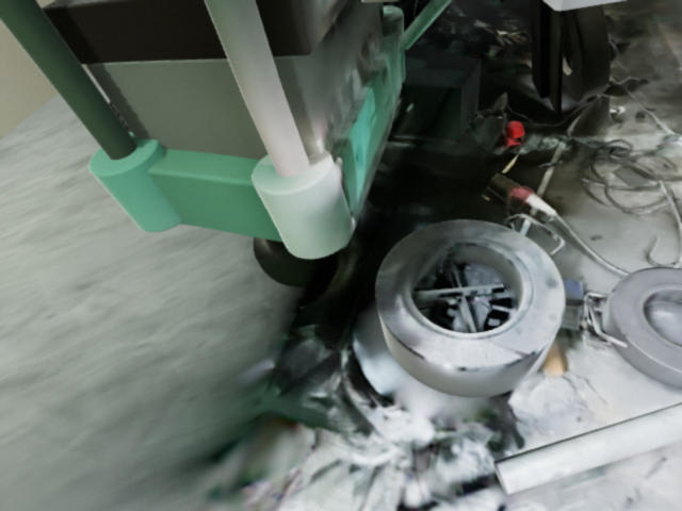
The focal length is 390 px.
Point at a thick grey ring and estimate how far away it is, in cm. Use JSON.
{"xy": [477, 317], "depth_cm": 90.3}
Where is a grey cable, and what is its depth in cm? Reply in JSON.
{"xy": [594, 256], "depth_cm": 101.5}
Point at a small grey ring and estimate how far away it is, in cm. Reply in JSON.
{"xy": [633, 307], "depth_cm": 86.4}
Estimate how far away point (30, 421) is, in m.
1.040
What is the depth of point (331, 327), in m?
1.047
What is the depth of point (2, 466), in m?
0.973
